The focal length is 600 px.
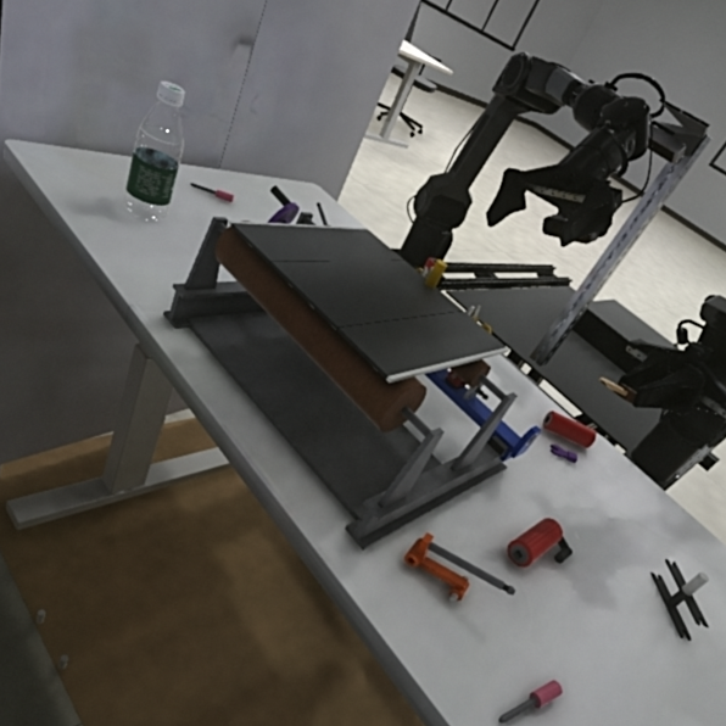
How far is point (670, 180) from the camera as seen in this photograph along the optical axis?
1008 mm

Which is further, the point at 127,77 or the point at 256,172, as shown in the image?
the point at 256,172

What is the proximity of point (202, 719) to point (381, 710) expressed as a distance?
1.223 ft

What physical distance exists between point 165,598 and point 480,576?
0.923m

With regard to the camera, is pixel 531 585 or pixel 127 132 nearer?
pixel 531 585

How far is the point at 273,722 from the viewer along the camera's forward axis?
1.110m

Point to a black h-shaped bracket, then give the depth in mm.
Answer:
[690,586], 641 mm

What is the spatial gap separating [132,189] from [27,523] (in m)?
0.774

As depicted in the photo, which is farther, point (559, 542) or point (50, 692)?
point (50, 692)

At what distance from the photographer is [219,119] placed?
1.149 metres

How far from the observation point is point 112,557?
1.259 m

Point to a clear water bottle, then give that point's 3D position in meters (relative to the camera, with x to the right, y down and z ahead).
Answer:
[141,191], at (-0.300, -0.231, 0.847)

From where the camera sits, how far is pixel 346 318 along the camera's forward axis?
544 mm

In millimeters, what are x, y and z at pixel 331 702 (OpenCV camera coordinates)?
(-64, 700, 1186)

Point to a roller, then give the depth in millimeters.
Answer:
(562, 429), 862 millimeters

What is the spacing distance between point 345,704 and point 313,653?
124 mm

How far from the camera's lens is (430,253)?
47.76 inches

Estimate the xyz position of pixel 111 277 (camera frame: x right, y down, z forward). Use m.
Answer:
(-0.298, -0.100, 0.733)

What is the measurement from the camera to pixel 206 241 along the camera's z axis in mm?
663

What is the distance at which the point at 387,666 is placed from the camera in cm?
47.9
